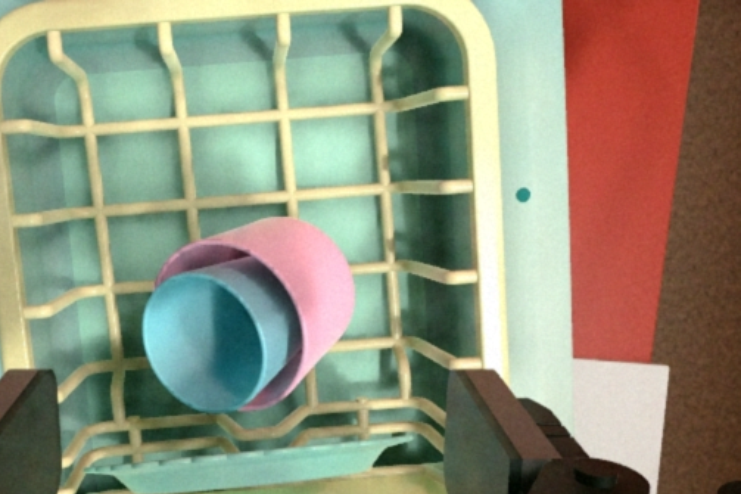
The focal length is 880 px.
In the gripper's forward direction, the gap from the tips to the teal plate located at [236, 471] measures 56 millimeters.
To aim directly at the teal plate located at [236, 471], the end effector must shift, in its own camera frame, down.
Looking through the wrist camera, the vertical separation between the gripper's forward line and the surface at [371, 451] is 39 millimeters down.
